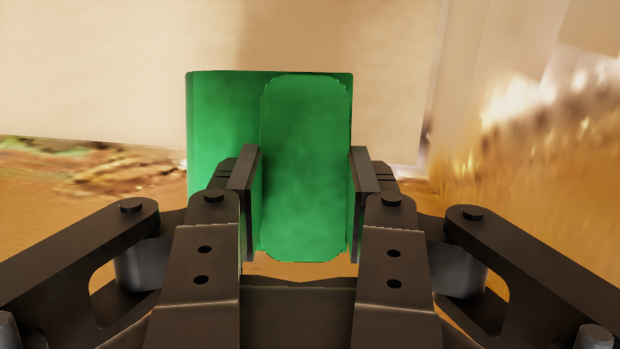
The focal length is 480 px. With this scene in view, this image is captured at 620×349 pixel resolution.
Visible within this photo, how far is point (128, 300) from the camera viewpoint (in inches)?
4.36

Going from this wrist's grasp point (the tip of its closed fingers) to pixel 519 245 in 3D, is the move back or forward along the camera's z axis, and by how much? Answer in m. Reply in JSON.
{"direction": "back", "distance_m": 0.056}

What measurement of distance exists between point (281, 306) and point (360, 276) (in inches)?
0.57

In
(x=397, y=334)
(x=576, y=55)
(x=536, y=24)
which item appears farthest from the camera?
(x=536, y=24)

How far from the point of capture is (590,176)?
13.7 centimetres

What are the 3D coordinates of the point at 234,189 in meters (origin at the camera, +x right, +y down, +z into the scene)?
(-0.019, 0.004, 0.123)

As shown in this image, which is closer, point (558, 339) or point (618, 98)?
point (558, 339)

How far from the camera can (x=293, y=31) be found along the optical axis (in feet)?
0.921

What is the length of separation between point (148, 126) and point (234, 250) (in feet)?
0.789

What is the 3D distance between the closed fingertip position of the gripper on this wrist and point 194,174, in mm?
45

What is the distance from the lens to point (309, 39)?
282 mm

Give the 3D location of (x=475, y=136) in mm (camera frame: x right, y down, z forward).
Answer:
(77, -18, 223)

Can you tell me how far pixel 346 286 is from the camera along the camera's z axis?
89 millimetres

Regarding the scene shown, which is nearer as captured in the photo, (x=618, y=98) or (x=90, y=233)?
(x=90, y=233)

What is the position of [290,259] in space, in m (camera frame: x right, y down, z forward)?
(-0.006, 0.027, 0.152)

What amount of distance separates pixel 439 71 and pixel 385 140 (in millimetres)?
54

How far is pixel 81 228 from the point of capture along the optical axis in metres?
0.102

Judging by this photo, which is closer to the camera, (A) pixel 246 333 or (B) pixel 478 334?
(A) pixel 246 333

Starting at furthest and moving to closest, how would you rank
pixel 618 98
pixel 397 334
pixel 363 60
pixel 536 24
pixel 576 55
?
1. pixel 363 60
2. pixel 536 24
3. pixel 576 55
4. pixel 618 98
5. pixel 397 334

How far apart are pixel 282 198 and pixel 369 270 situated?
71 mm

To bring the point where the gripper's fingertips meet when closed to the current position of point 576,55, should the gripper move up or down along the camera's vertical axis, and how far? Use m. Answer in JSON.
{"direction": "up", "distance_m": 0.039}

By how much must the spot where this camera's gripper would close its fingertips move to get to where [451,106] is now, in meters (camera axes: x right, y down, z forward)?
(0.079, -0.039, 0.106)

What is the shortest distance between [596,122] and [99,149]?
27.4 cm

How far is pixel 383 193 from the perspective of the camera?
0.117m

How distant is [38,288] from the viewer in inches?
3.33

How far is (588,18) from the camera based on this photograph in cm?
14.6

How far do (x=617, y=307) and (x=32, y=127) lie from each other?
0.325m
